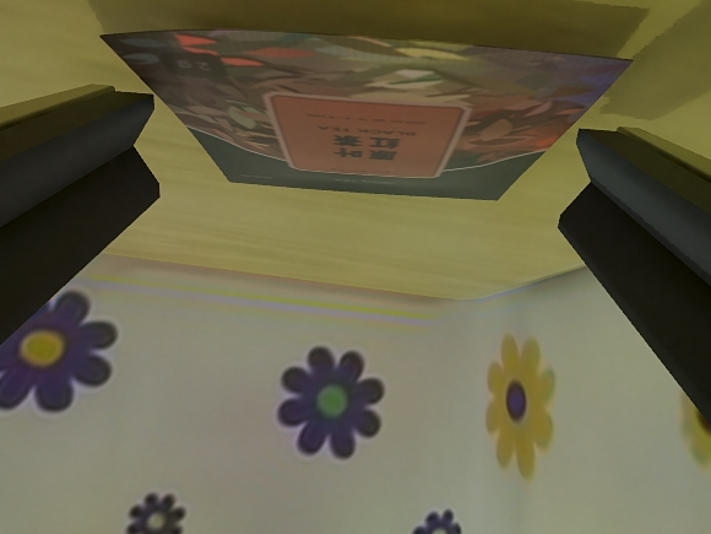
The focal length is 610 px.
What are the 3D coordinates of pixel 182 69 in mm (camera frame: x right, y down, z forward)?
(-29, -33, 102)

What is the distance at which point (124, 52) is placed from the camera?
0.312 ft

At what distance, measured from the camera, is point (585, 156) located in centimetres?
11.1

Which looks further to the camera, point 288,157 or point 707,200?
point 288,157

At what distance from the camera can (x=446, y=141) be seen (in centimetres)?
12.5

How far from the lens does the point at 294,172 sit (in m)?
0.159

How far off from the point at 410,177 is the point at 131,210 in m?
0.073

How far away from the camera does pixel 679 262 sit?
82 mm

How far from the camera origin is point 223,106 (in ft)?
0.381

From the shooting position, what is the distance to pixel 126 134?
0.349 ft

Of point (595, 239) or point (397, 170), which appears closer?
point (595, 239)

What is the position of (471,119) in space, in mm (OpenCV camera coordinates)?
(22, -28, 113)

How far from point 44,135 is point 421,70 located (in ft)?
0.183

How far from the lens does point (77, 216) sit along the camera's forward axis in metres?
0.091

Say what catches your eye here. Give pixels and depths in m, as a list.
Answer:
- red tea bag (228, 101): 0.113 m

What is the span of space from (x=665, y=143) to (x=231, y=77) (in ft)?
0.244

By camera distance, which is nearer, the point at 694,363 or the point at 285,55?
the point at 694,363
